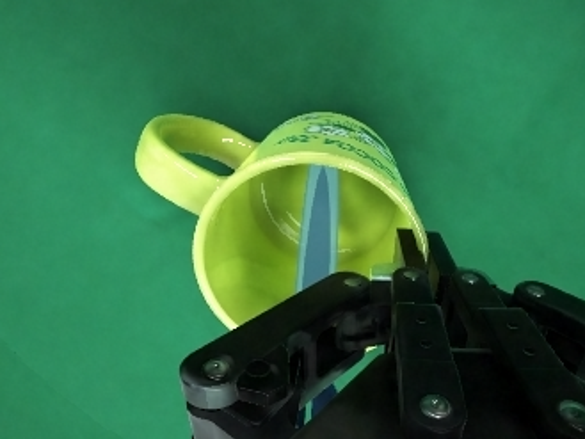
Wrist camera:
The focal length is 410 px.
Q: What's the 3D distance the spot at <303, 146> to the spot at <43, 407>? Reply in plain English.
A: 34.4 cm or so.
Q: What's the 3D distance the spot at <196, 47> to the spot at <41, 214>? Reply in plain English.
A: 14.2 cm or so.
Q: What's the 3D distance the spot at <118, 281> to the spot at <205, 315>? Reply in plain English.
A: 6.0 cm or so.
Q: distance camera the spot at <118, 281>
Reply in plain English.
A: 29.4 cm, roughly.
Q: how far away is the spot at <196, 47> from the camera in this shot
Reply in plain English.
A: About 23.5 cm from the camera.
Q: Give me the range from the camera to the spot at <463, 418>. Reply in plain English.
A: Around 6.2 cm.
Q: Of the spot at <41, 214> and the spot at <303, 146>, which lies nearer to the camera? Reply in plain English.
A: The nearer one is the spot at <303, 146>.
